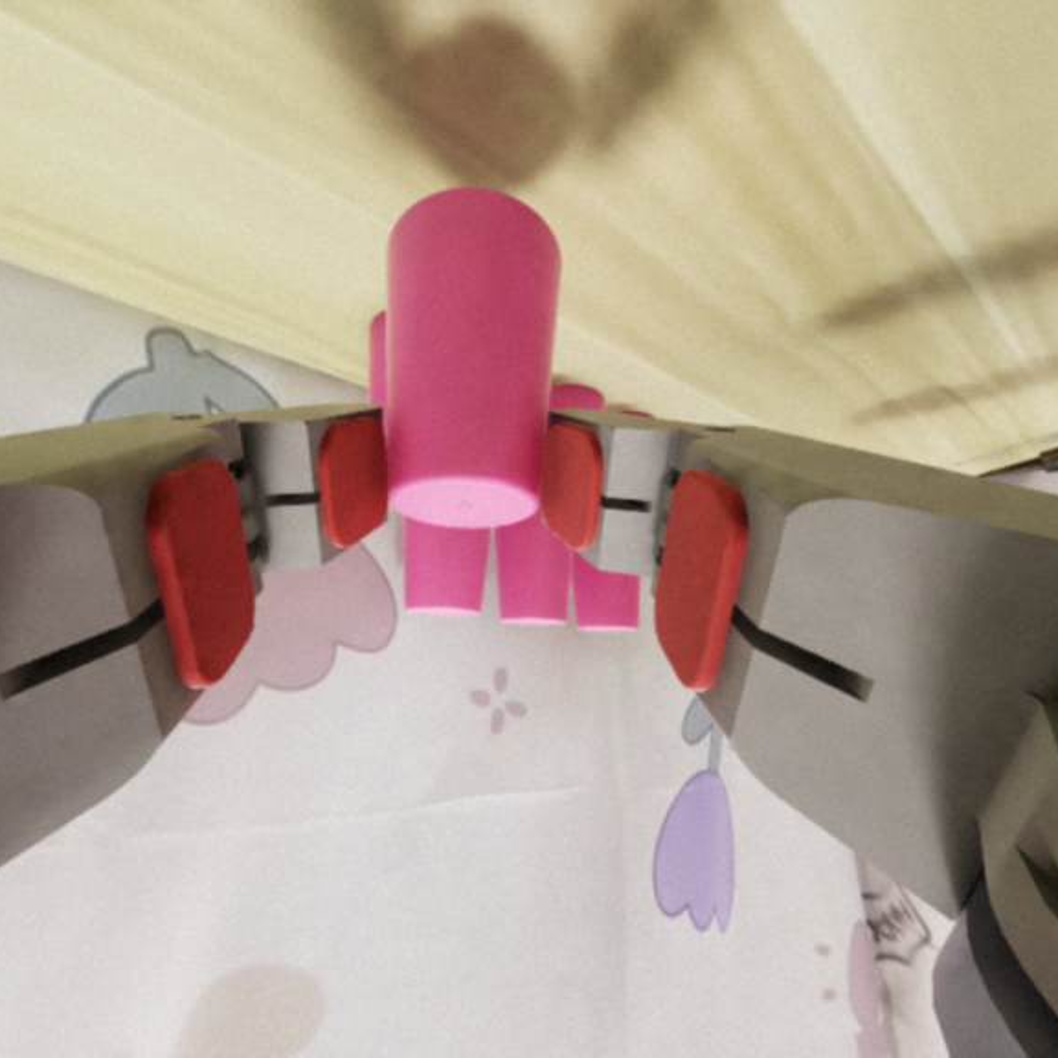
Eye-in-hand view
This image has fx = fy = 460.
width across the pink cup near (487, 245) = 1.9 inches
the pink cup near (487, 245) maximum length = 3.8 inches
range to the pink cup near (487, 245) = 5.0 inches
